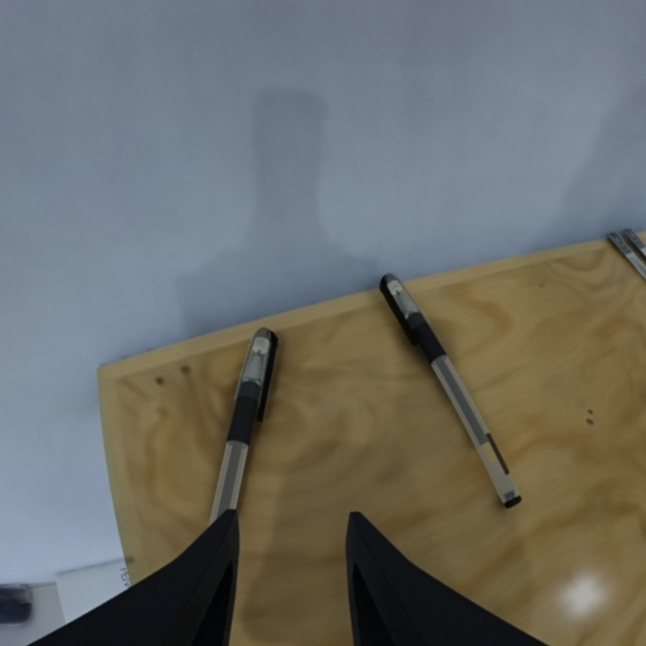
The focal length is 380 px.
How far is the point at 502,598 from me, looking through this camera?
A. 14.0 inches B. 23.6 inches C. 5.0 inches D. 8.4 inches
C
Which of the two, the clear pen seen at 231,468 or the point at 133,161, is further from the camera?
A. the clear pen seen at 231,468 B. the point at 133,161
A
Ranking the point at 182,38 and the empty refill packet seen at 614,237 by distance from the camera, which comes out farther?
A. the empty refill packet seen at 614,237 B. the point at 182,38
A
Can you tell how far the point at 515,301 is from the camera?
A. 9.5 inches B. 5.2 inches
A
Estimate the camera's range to the point at 234,12.
A. 0.6 inches B. 3.6 inches C. 1.1 inches D. 2.0 inches
B
